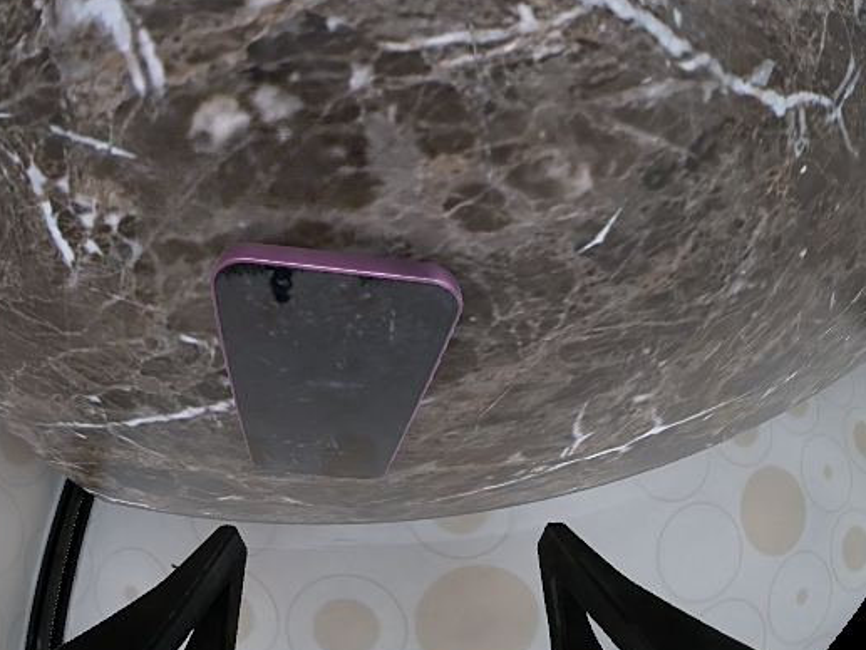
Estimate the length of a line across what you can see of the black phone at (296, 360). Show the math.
True span ≈ 7.0 cm
Edges: (223, 352), (432, 375)
Apparent span = √((432 − 223)² + (375 − 352)²) = 210 px
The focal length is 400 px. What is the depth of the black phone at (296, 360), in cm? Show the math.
Distance from the camera = focal length × true span / apparent span = 400 × 7.0 / 210 = 13.3 cm
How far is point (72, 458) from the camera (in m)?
0.227
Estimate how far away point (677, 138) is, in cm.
8.8
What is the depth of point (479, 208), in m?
0.103
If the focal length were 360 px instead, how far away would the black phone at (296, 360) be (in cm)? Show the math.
Distance from the camera = focal length × true span / apparent span = 360 × 7.0 / 210 = 12.0 cm
